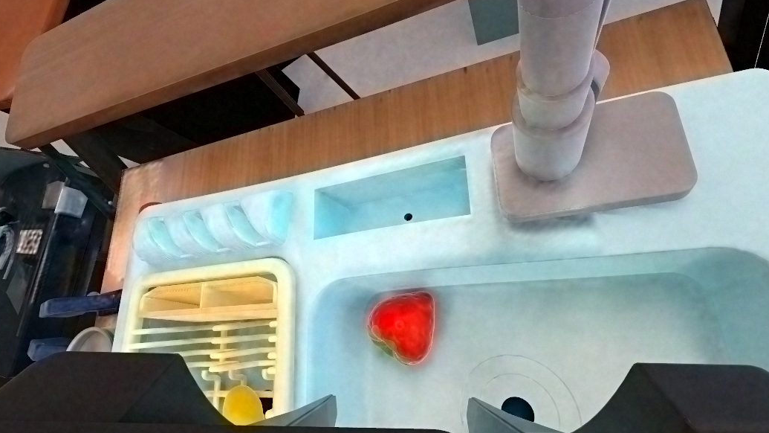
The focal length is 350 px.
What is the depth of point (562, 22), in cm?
7.8
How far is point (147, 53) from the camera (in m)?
0.290
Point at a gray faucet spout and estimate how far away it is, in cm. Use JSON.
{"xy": [562, 31], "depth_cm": 8.0}
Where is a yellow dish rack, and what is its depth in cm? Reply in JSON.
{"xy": [261, 291], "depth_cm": 22.2}
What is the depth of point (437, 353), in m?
0.221
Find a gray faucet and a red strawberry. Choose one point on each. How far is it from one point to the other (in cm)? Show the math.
Gray faucet: at (620, 146), depth ≈ 15.0 cm
Red strawberry: at (387, 326), depth ≈ 19.2 cm
Gap across the image ≈ 13.6 cm
Depth gap = 19.2 − 15.0 = 4.2 cm
Total distance = √(gap across the image² + depth gap²) = √(13.6² + 4.2²) = 14.2 cm
